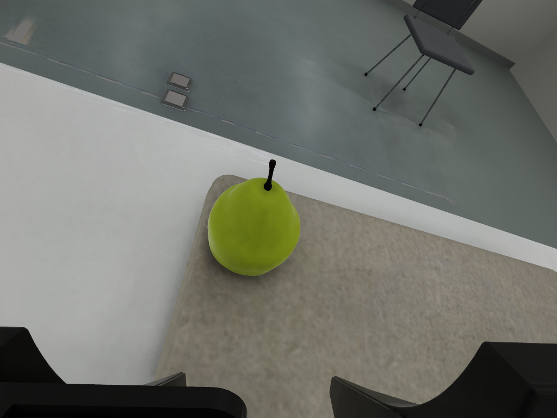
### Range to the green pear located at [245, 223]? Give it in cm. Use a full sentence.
Measured from the camera, the green pear located at [245, 223] is 18.2cm away.

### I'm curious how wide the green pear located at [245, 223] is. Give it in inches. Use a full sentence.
The estimated width of the green pear located at [245, 223] is 2.7in.

